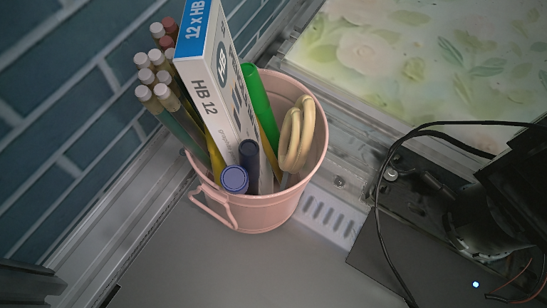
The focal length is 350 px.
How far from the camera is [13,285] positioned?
22.7 cm

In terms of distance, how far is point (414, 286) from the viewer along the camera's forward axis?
30.7cm

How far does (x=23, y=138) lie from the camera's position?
211mm

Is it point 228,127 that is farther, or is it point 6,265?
point 6,265

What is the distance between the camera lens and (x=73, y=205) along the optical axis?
0.956 feet

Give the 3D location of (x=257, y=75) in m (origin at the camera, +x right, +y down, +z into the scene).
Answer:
(-0.011, -0.053, 0.237)

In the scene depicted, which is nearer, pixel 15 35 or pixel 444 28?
pixel 15 35

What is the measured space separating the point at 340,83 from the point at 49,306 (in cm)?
34.7

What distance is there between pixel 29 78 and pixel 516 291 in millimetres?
406

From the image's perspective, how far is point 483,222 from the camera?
10.92 inches

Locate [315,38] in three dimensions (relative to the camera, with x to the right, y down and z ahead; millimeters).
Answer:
(50, -139, 420)

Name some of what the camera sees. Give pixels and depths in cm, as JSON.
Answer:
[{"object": "cream scissors", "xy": [299, 135], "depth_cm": 23.8}, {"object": "yellow pencil", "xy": [264, 140], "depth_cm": 27.4}]

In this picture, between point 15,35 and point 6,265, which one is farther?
point 6,265

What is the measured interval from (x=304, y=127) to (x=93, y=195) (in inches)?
8.10

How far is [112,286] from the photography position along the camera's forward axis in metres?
0.32

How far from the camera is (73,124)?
0.793 ft

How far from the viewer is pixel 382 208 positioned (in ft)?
1.07

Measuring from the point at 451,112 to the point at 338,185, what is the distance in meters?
0.16
